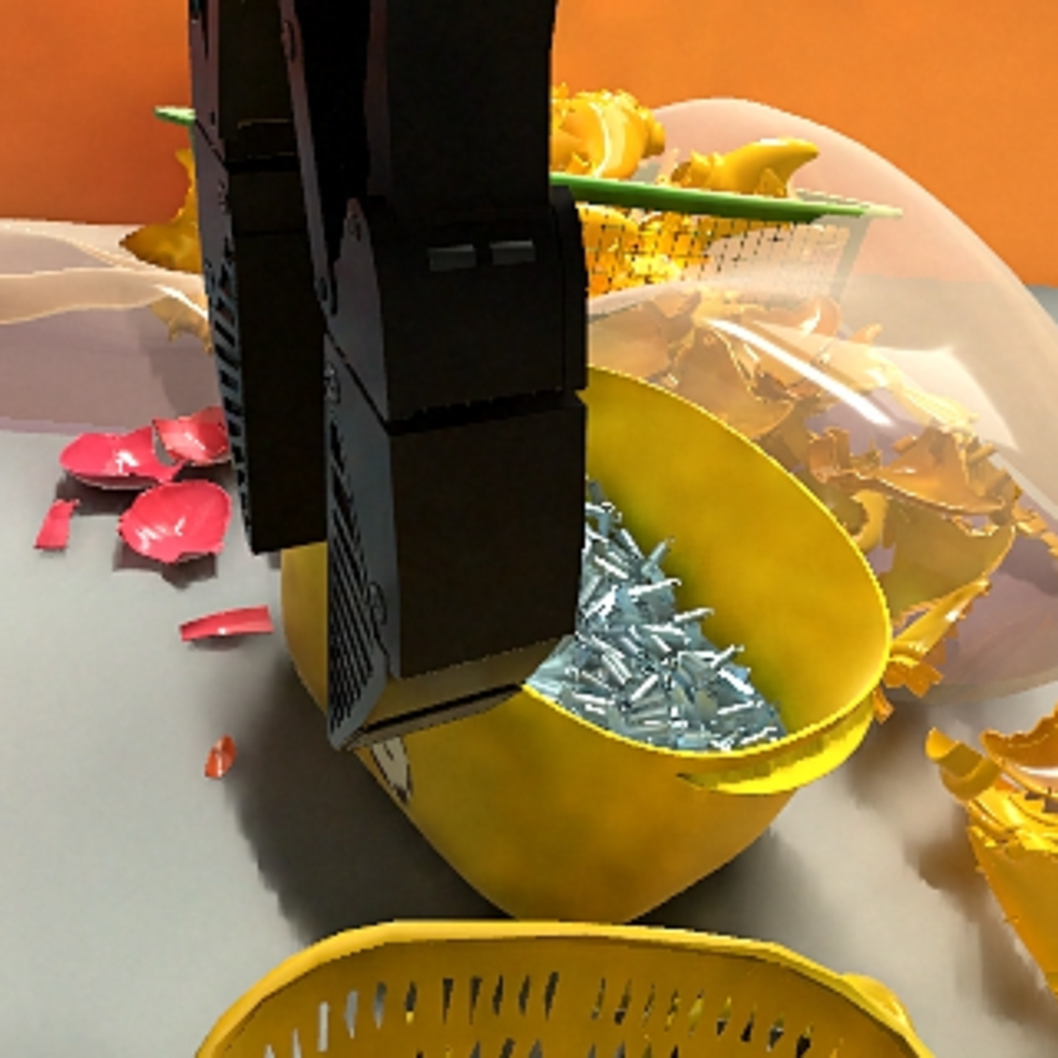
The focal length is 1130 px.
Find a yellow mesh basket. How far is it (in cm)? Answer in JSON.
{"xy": [302, 976], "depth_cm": 24.4}
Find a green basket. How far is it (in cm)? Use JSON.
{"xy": [656, 196], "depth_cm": 51.5}
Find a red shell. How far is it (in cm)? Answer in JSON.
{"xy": [117, 451], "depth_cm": 47.9}
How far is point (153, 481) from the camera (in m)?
0.462
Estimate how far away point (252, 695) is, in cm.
39.7
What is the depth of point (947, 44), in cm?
90.3
